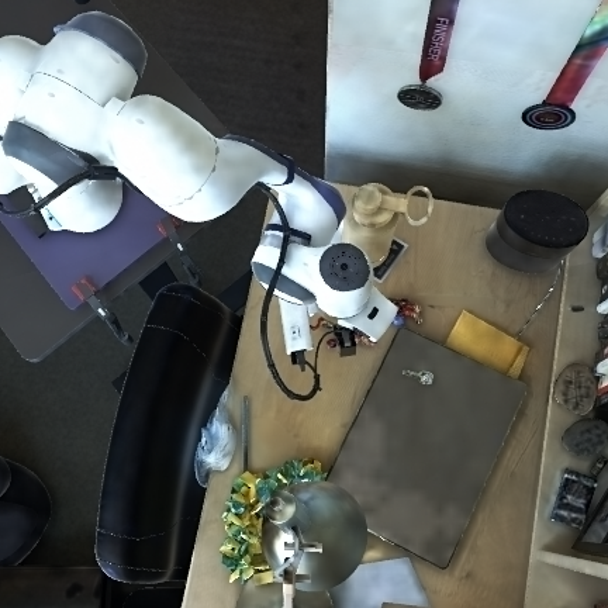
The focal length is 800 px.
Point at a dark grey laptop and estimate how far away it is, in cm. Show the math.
Location: (427, 455)
Edge pixels: (379, 537), (465, 354)
Apparent size = sqrt((465 - 379)**2 + (537 - 354)**2) = 202 px
Physical size ~ 35.6 cm
Depth = focal length * physical size / apparent size = 800 * 35.6 / 202 = 141.0 cm
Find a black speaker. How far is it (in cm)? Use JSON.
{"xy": [538, 225], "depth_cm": 134.0}
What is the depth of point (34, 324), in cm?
156.4
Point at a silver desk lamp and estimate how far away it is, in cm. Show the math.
Location: (334, 535)
Edge pixels: (262, 538), (357, 566)
Apparent size = sqrt((357 - 262)**2 + (566 - 538)**2) = 99 px
Physical size ~ 12.8 cm
Depth = focal length * physical size / apparent size = 800 * 12.8 / 99 = 103.4 cm
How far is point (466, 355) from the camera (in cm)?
144.7
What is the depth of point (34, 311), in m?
1.571
